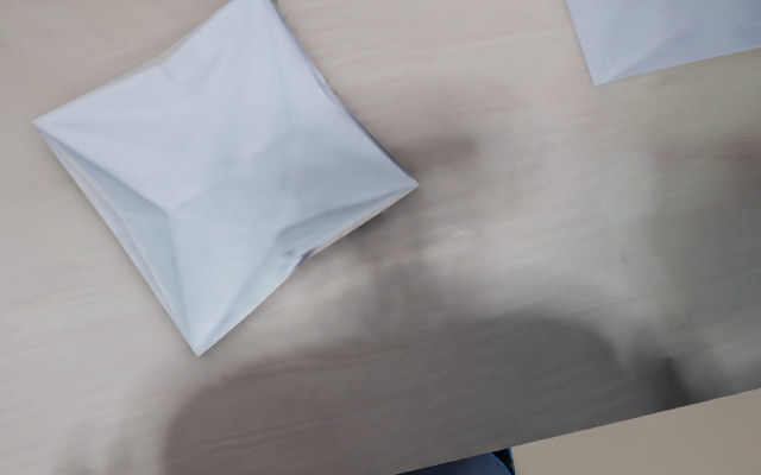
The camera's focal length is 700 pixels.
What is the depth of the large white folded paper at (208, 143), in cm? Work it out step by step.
Physical size ≈ 18.7 cm
Edge pixels: (145, 62), (299, 260)
Size in pixels = √((299 - 145)² + (260 - 62)²) = 251 px
Distance from the camera = focal length · physical size / size in pixels = 700 · 18.7 / 251 = 52.2 cm
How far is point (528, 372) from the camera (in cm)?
54.0
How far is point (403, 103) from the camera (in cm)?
57.6
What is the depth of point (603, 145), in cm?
58.4
